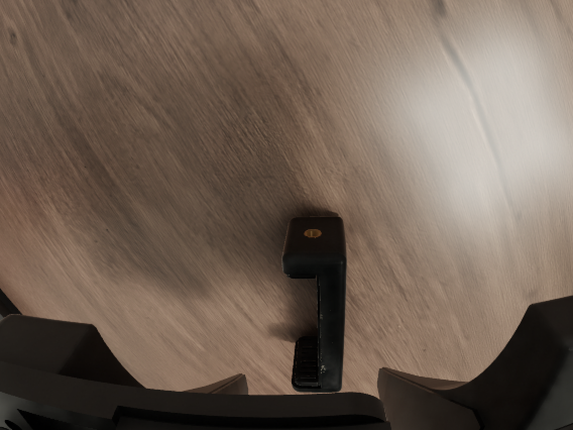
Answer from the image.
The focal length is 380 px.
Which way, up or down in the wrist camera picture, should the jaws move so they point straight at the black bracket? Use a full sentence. For pointing at the black bracket, the required shift in the wrist image is up.
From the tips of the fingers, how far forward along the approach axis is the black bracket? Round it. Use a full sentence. Only counting the approach direction, the black bracket is forward of the fingertip plane by 2 centimetres.
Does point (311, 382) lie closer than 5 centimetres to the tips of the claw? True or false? true
